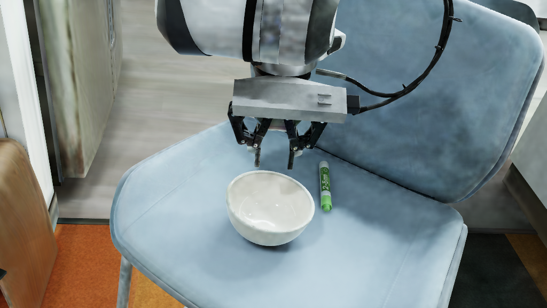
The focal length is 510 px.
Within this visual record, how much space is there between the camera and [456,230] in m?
0.795

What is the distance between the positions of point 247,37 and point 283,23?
0.038 m

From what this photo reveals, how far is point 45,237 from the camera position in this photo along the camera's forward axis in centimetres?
131.3

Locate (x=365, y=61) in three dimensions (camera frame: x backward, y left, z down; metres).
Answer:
(-0.889, -0.160, -0.161)

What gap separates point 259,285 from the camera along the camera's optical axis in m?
0.688

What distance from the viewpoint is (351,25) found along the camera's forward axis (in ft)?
2.905

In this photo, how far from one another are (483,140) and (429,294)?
0.280m

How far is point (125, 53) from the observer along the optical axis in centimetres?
234.7

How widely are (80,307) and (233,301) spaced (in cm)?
79.7

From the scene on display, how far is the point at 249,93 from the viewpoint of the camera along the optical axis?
0.586 meters

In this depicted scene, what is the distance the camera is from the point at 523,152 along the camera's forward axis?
6.102 feet

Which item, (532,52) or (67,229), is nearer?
(532,52)

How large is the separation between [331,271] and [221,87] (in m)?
1.612

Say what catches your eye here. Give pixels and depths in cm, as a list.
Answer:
- white bowl (286,208): 79.3 cm
- green marker (323,176): 88.0 cm

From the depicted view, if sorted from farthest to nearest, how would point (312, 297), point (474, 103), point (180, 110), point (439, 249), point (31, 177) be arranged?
point (180, 110) → point (31, 177) → point (474, 103) → point (439, 249) → point (312, 297)

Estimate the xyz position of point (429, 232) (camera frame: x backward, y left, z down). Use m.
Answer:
(-0.799, -0.244, 0.123)

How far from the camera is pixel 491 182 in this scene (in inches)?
77.97

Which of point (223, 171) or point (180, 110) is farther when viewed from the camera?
point (180, 110)
